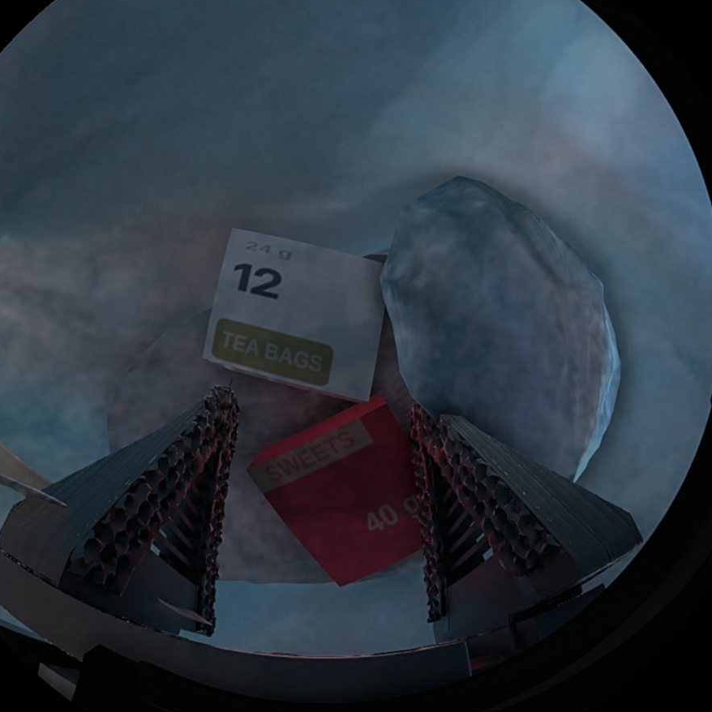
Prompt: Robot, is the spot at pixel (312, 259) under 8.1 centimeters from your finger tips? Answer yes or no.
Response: Yes.

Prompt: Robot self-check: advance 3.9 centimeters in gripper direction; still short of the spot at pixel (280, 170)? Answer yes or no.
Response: No.

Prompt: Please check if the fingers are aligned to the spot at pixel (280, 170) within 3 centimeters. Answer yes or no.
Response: No.

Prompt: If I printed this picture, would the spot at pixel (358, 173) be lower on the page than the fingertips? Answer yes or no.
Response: No.

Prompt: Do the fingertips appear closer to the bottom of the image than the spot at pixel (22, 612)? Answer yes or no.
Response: No.

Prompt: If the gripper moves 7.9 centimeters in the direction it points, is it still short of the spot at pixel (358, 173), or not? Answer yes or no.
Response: No.

